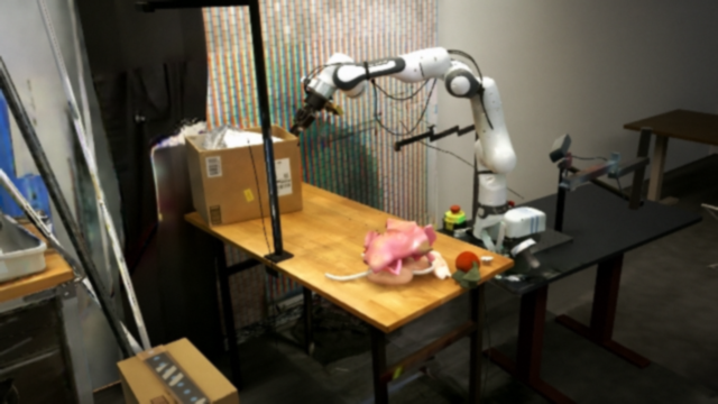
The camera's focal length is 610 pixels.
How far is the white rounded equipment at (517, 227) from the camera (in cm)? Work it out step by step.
Physical size ~ 26.0 cm
Edge pixels: (482, 240), (546, 218)
Size in the image = sqrt((546 - 482)**2 + (240 - 218)**2) = 68 px
Depth = focal length * physical size / size in the image = 610 * 26.0 / 68 = 233.2 cm
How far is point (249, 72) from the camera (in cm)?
286.3
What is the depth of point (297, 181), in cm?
248.6
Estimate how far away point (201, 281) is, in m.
2.860
